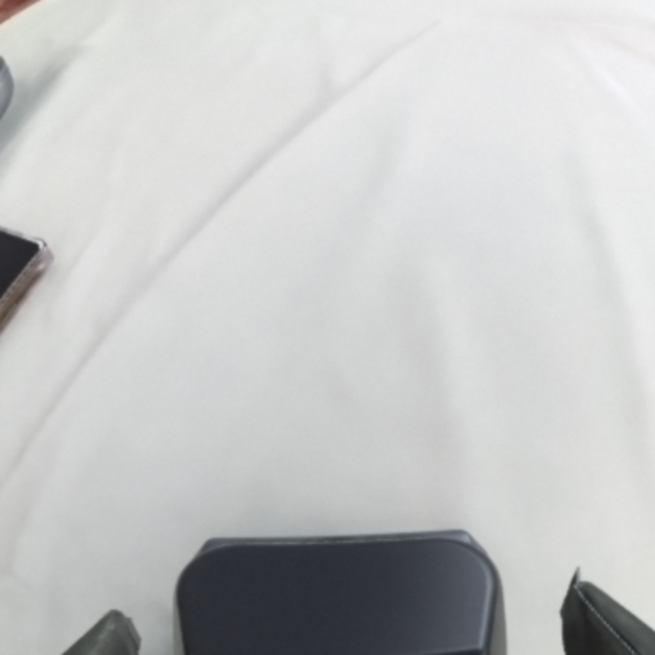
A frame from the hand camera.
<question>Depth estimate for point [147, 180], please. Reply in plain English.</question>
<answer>Its depth is about 27.7cm.</answer>
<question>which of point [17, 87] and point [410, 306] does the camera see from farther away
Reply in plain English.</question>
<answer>I think point [17, 87].</answer>
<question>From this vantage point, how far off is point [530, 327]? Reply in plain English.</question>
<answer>It's roughly 20.9cm from the lens.</answer>
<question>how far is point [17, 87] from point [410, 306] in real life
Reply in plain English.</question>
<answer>It comes to 43.2cm.</answer>
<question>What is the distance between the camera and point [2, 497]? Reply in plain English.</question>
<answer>I'd estimate 17.8cm.</answer>
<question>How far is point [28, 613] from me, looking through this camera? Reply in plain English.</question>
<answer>I'd say 15.1cm.</answer>
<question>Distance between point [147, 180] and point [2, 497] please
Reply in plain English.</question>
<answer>~18.6cm</answer>
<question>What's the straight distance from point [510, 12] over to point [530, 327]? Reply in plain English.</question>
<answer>About 37.5cm apart.</answer>
